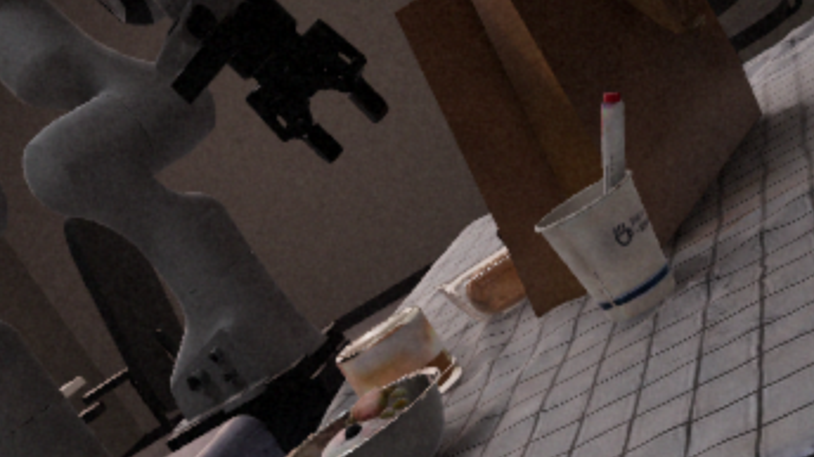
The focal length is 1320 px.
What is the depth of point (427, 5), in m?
1.011
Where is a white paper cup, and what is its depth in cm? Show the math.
Location: (609, 247)
Edges: (572, 270), (652, 230)
Apparent size = √((652 - 572)² + (270 - 230)²) = 89 px
Real size ≈ 6.0 cm
Distance from the camera = focal length × real size / apparent size = 1320 × 6.0 / 89 = 89.0 cm
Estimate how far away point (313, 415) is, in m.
1.564
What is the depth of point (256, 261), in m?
1.584
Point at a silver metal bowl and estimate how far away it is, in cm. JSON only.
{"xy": [393, 451], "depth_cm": 83.3}
